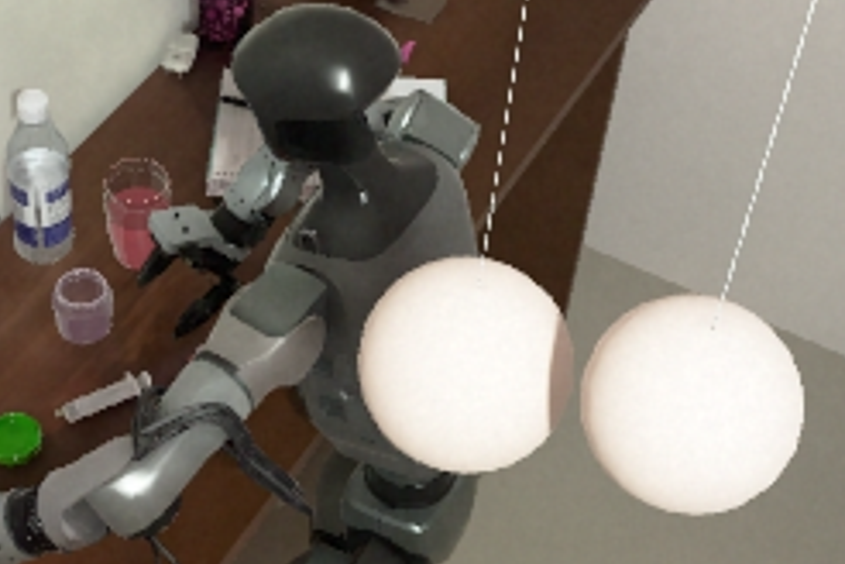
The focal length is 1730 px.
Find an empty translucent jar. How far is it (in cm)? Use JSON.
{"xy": [70, 300], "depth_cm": 187.5}
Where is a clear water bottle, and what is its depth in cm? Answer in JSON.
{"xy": [36, 156], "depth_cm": 182.2}
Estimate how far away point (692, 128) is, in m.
2.789
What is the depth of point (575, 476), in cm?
269.0
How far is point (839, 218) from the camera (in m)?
2.741
